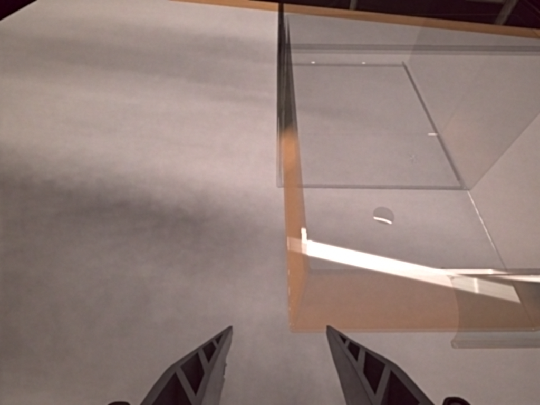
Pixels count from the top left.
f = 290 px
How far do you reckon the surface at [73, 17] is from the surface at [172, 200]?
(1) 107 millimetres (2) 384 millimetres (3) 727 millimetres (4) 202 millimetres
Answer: (2)
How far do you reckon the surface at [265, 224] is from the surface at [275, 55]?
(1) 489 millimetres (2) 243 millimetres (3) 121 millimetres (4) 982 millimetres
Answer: (2)
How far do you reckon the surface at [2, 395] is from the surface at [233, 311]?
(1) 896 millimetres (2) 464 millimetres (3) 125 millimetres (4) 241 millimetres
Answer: (3)
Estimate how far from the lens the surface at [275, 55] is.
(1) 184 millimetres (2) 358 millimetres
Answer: (2)
